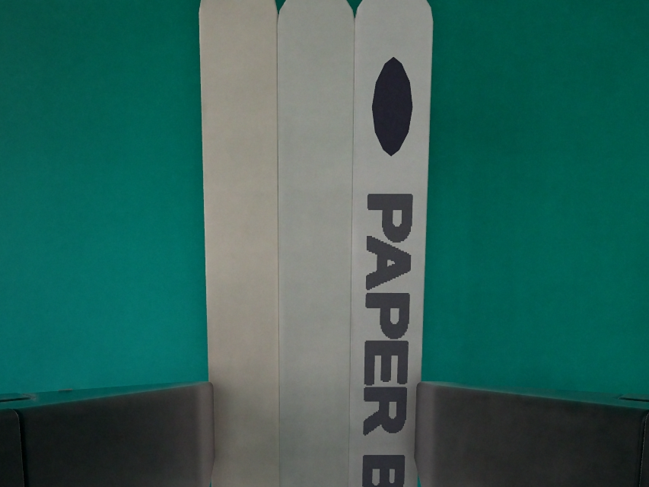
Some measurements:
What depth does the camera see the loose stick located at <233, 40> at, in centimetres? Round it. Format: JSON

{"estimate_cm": 8}

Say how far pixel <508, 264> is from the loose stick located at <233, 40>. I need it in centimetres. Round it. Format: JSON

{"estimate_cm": 7}

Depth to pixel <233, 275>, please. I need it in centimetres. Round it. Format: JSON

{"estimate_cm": 9}

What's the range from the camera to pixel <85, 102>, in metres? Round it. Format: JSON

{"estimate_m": 0.12}

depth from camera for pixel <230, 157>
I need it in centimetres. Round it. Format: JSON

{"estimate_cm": 8}

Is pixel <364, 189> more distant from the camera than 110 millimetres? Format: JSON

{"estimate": false}

